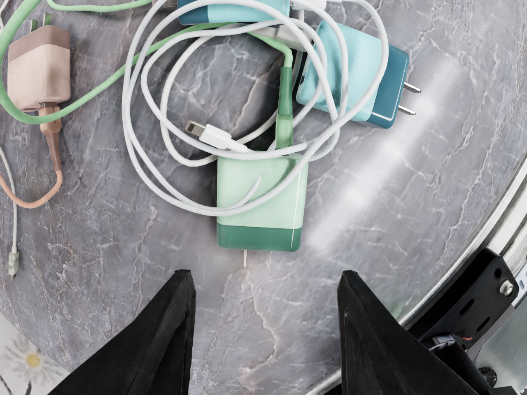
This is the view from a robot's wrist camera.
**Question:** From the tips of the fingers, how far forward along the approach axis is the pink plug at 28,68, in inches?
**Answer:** 2.3 in

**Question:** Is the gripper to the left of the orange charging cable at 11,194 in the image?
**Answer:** no

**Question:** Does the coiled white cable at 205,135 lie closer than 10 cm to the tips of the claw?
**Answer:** yes

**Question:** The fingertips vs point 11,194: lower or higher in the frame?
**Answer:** lower

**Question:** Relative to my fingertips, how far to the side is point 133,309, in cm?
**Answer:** left by 9.6 cm

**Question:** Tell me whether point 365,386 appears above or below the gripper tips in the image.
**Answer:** below

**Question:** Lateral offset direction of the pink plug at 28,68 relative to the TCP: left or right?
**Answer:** left

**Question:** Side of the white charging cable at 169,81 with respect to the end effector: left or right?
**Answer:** left

